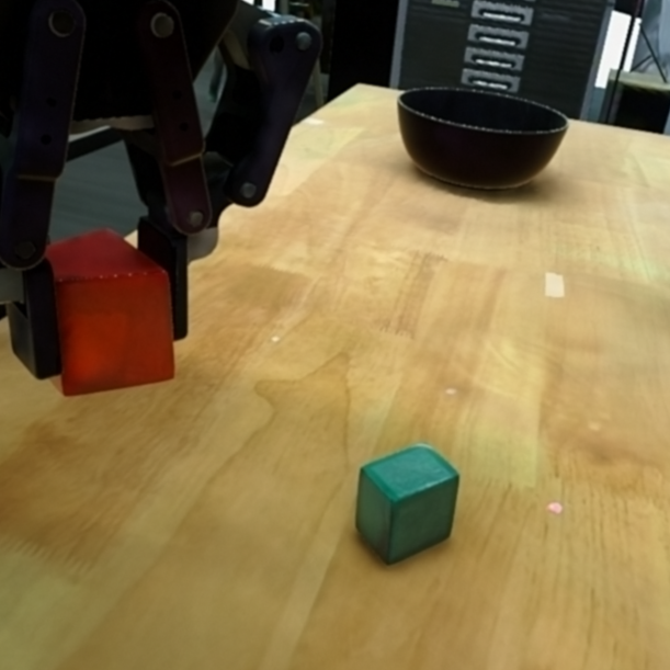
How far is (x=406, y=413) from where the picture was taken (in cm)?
38.4

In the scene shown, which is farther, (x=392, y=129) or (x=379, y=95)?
(x=379, y=95)

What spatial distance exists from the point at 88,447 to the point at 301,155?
0.48 metres

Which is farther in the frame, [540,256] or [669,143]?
[669,143]

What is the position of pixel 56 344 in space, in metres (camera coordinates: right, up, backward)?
(-0.079, -0.002, -0.216)

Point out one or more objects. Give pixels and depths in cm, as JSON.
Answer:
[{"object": "green block", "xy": [418, 507], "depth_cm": 28.9}, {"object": "black bowl", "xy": [463, 150], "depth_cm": 66.2}]

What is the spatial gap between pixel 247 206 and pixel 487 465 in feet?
0.61

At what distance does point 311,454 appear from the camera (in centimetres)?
35.0

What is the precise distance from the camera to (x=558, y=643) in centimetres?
27.2

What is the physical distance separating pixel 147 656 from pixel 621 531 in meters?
0.20

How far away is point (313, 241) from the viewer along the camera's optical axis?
0.56 metres

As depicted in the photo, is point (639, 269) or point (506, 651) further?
point (639, 269)

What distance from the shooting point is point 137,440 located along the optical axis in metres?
0.35

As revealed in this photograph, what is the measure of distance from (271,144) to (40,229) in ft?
0.24

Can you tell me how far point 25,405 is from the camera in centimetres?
36.4

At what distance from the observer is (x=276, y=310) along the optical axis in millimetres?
465

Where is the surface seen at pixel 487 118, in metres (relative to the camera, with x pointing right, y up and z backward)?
(0.168, 0.238, -0.796)

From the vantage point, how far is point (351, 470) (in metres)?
0.34
